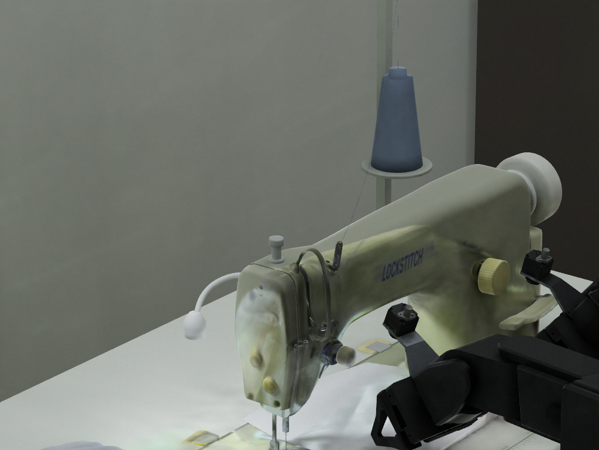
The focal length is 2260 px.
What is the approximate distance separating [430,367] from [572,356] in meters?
0.171

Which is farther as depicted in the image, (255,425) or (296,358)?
(255,425)

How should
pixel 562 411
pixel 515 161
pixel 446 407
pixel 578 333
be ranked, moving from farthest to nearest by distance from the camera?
pixel 515 161
pixel 578 333
pixel 446 407
pixel 562 411

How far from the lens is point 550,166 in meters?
2.600

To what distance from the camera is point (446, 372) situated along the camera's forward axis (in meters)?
2.239

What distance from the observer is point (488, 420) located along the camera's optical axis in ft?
8.023

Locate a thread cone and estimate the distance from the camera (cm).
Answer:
[399, 101], 279.4 cm

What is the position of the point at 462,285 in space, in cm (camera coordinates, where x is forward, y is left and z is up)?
(249.0, -18.0, -6.7)

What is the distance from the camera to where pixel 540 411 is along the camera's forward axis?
214.7 cm

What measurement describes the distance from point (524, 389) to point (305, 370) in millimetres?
257

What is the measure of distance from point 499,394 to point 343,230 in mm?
282

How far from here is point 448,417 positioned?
2.257 m

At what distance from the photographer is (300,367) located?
2.300m

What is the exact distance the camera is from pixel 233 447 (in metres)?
2.395

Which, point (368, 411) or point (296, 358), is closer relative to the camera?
point (296, 358)

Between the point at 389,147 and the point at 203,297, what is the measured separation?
534mm

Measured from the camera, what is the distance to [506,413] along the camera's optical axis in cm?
219.8

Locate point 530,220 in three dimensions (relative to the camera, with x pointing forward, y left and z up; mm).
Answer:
(2569, -263, 5)
